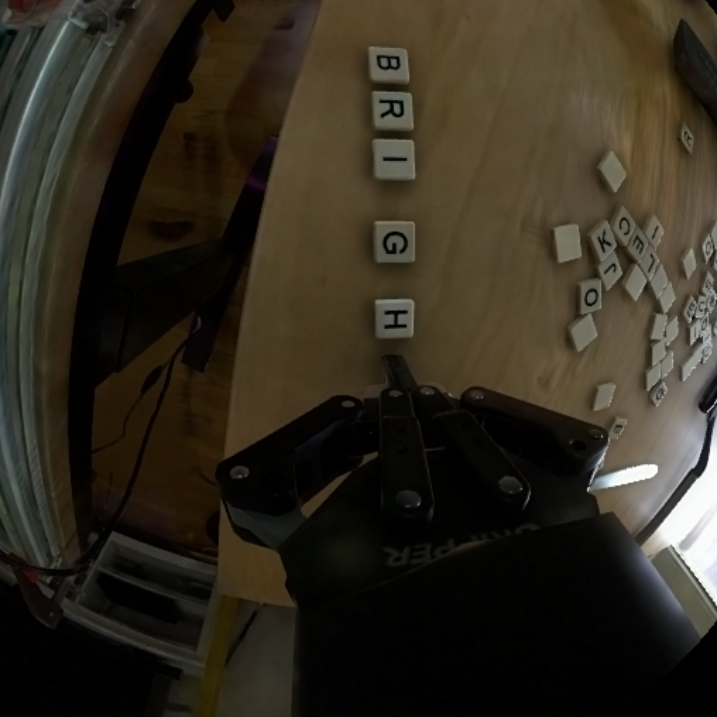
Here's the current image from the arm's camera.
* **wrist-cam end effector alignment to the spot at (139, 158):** Left by 0.15 m, then up by 0.12 m.
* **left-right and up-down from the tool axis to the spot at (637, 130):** Right by 0.17 m, then up by 0.15 m.
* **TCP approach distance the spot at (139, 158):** 0.04 m.
